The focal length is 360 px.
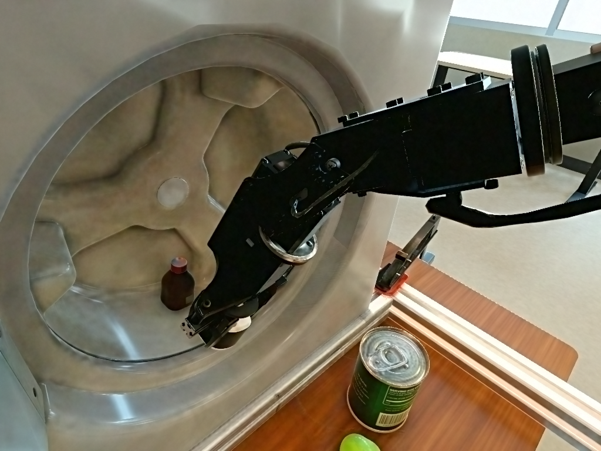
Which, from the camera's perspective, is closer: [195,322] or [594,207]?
[594,207]

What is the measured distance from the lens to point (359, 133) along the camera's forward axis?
151 mm

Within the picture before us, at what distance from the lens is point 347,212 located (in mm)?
342

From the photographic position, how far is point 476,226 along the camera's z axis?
0.154 meters

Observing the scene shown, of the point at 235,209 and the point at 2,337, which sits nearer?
the point at 2,337

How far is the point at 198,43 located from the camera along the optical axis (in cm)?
17.7

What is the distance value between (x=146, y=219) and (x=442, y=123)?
25.6 cm

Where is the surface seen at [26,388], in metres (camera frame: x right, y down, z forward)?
(-0.125, 0.074, 0.163)

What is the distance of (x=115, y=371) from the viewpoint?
243mm

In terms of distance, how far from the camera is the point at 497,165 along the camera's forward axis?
0.115m

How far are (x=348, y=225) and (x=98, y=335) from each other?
227 millimetres

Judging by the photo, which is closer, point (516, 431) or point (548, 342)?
point (516, 431)

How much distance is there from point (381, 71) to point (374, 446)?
1.051 ft

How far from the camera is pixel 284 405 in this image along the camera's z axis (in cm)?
38.0

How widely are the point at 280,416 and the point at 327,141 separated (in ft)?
1.042

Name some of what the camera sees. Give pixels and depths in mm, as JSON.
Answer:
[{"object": "green tin can", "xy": [379, 416], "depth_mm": 350}]

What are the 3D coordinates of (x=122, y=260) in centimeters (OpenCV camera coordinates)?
(-15.9, 3.1, 32.0)

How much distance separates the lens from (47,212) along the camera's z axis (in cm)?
24.4
